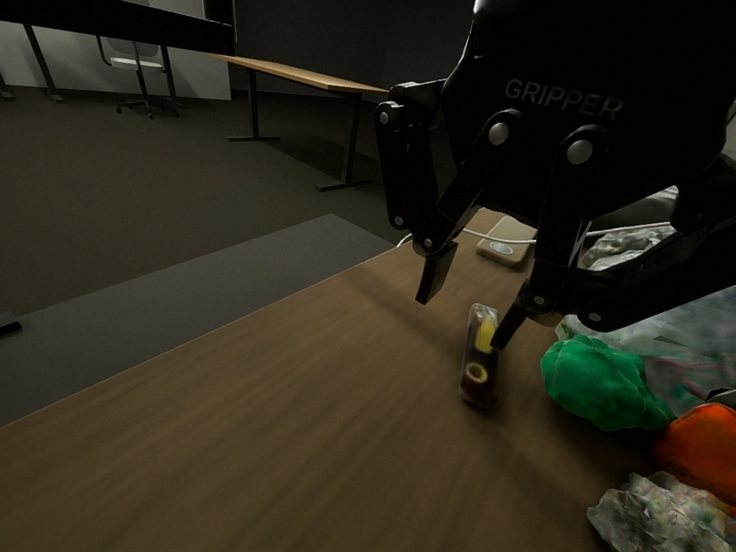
[INFO] depth reading for the rectangular bar located at 483,379: 20.0 centimetres
[INFO] closer to viewer the spot at pixel 605,451 vs the spot at pixel 507,231: the spot at pixel 605,451
[INFO] depth of the spot at pixel 650,290: 9.4 centimetres
